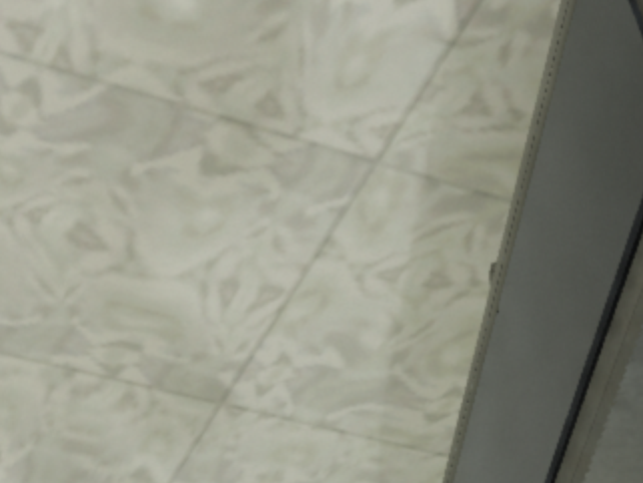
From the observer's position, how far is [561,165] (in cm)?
61.8

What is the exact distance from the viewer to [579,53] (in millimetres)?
589

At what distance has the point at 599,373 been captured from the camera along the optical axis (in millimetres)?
570

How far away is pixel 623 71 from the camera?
53.0 cm

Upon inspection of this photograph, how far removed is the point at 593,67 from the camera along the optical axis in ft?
1.866

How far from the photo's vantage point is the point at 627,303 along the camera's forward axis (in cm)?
53.4

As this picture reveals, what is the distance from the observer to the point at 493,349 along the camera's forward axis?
75.5 centimetres

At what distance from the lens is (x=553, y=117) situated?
631mm

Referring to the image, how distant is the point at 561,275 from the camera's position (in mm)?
617

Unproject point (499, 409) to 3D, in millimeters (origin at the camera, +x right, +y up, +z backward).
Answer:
(98, -93, -739)
